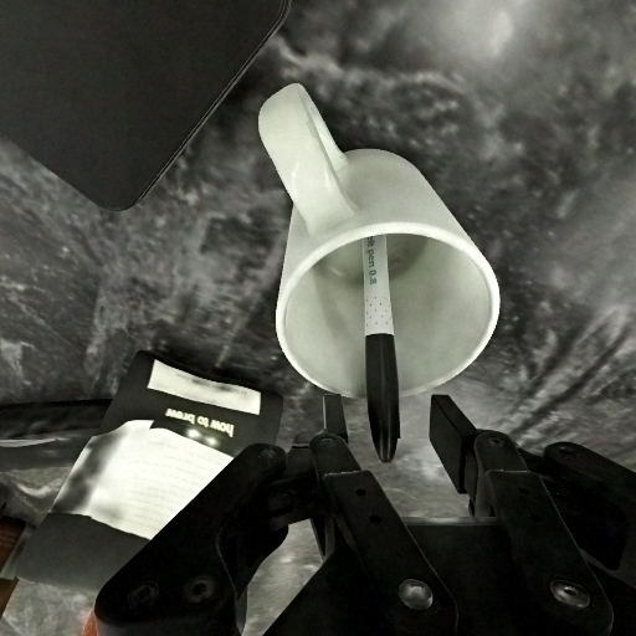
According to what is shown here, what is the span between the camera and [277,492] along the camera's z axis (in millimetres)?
109

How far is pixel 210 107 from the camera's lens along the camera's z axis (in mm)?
159

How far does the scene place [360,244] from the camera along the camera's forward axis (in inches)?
8.56

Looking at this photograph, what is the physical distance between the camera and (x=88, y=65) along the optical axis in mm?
149

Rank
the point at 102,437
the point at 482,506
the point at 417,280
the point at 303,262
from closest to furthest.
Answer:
1. the point at 482,506
2. the point at 303,262
3. the point at 417,280
4. the point at 102,437

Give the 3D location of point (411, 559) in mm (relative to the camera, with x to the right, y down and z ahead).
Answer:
(17, 44, 69)

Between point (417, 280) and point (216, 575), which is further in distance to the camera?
point (417, 280)

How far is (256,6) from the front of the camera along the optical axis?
0.138 meters

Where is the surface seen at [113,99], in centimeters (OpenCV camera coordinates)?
(-8.3, -8.9, 15.6)

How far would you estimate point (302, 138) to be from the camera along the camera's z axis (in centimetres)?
11.7

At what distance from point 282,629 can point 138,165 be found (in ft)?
0.584

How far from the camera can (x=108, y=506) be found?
0.219 metres

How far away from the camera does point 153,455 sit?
0.788 feet

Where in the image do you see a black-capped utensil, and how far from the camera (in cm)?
[383, 400], 15.0 cm

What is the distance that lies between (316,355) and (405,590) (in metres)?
0.110

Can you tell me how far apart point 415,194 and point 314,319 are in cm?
7.4

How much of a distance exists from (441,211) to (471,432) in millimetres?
77

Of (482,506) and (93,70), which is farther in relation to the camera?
(93,70)
